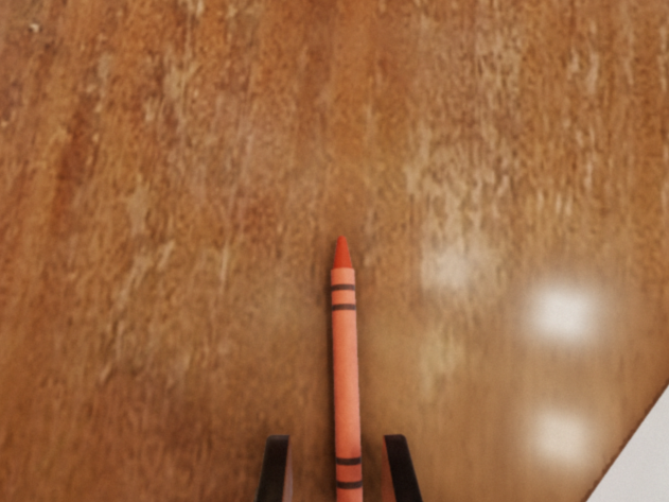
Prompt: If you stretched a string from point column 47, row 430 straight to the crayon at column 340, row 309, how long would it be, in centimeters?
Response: The distance is about 10.5 cm.

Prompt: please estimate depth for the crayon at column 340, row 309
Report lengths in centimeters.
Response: It's roughly 15.9 cm from the lens.

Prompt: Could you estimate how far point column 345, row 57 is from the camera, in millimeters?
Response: About 190 mm.

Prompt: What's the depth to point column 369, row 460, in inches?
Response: It's about 6.1 in away.

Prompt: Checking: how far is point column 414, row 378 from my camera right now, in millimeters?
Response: The depth is 162 mm.

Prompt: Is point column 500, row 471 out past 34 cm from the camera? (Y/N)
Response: N

